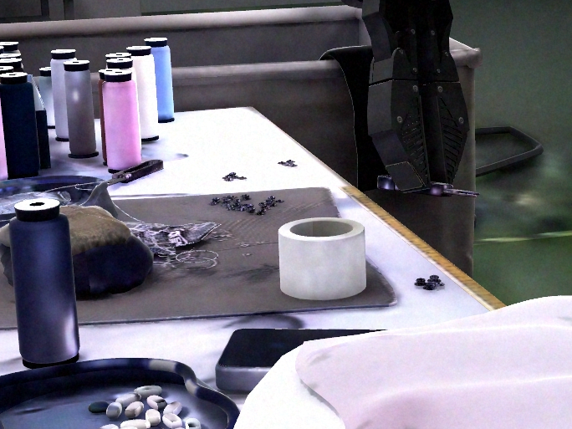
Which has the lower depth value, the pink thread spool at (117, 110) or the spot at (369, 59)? the pink thread spool at (117, 110)
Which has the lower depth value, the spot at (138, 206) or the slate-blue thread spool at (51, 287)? the slate-blue thread spool at (51, 287)
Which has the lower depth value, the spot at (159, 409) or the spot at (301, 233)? the spot at (159, 409)
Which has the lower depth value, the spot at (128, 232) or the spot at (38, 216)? the spot at (38, 216)
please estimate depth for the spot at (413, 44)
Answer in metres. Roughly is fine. about 0.92 meters
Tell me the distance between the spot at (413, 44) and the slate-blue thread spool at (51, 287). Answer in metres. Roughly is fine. about 0.29 meters
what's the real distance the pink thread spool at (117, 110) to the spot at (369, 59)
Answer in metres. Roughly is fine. about 0.49 meters
